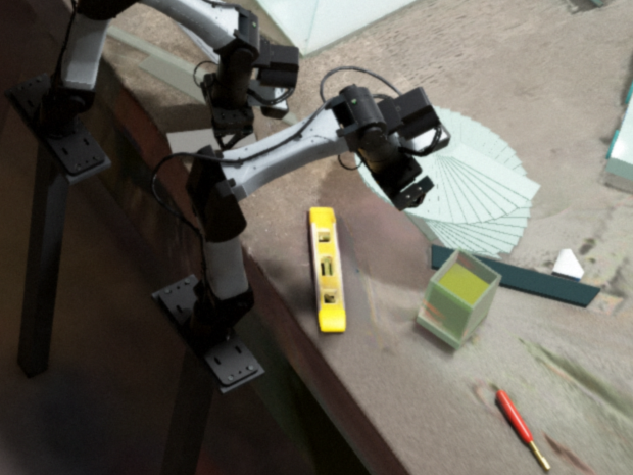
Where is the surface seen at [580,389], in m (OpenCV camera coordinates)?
(0.424, 0.244, 4.207)

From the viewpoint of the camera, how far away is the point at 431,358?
4199 mm

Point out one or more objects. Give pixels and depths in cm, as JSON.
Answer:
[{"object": "short translucent strip", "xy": [173, 77], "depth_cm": 442.9}, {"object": "long dark teal panel", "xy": [530, 280], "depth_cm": 429.7}, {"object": "long translucent strip", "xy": [166, 57], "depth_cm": 444.4}, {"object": "green glass container", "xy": [458, 321], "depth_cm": 415.7}, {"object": "yellow spirit level", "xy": [331, 288], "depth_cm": 422.5}, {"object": "small white angular block", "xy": [568, 271], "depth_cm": 431.8}]

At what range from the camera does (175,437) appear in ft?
14.509

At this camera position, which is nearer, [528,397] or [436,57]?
[528,397]

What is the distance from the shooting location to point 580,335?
13.993 feet

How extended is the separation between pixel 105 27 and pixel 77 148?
296 mm

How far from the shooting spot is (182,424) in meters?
4.368

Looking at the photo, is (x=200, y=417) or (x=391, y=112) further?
(x=200, y=417)

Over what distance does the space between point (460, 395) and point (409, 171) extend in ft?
1.438

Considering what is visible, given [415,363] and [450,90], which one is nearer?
[415,363]

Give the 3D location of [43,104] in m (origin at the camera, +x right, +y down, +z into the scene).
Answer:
(-0.446, -0.217, 4.281)

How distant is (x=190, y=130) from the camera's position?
14.369 ft

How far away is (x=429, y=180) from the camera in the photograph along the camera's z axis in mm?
3937

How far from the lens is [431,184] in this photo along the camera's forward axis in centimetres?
393.4

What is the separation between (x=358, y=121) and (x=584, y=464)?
2.411 feet

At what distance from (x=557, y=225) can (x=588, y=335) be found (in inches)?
8.54

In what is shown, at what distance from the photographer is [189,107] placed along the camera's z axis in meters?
4.405
